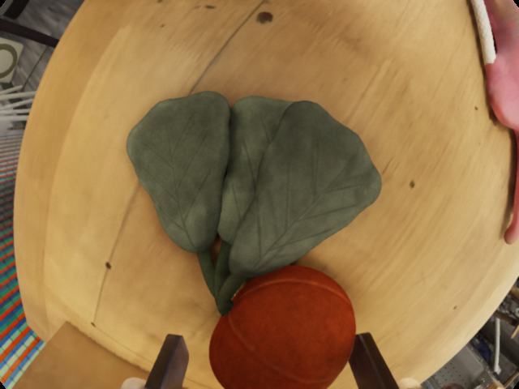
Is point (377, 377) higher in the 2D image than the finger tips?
No.
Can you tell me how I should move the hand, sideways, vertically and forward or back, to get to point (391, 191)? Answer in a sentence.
Seen from the gripper's frame, the fingertips reach point (391, 191) by moving 7.5 centimeters to the right, 6.6 centimeters up and 3.8 centimeters forward.
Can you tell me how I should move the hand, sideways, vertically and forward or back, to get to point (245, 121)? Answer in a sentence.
Seen from the gripper's frame, the fingertips reach point (245, 121) by moving 1.2 centimeters to the left, 10.3 centimeters up and 3.4 centimeters forward.
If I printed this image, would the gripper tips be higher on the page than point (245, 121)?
No.
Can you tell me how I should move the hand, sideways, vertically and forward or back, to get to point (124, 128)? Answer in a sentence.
Seen from the gripper's frame, the fingertips reach point (124, 128) by moving 8.6 centimeters to the left, 10.5 centimeters up and 4.1 centimeters forward.
